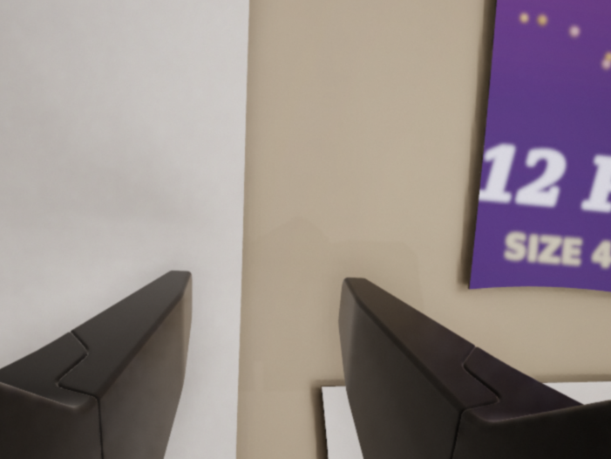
**Question:** Is distance camera to the spot at pixel (169, 254) smaller than 30 cm?
a: No
b: Yes
**Answer:** b

**Question:** Depth to the spot at pixel (206, 366), please.
a: 4.9 cm
b: 22.3 cm
c: 13.4 cm
d: 8.1 cm
**Answer:** c

**Question:** Check whether the distance from the camera to the spot at pixel (191, 126) is below 20 cm.
a: Yes
b: No
**Answer:** a

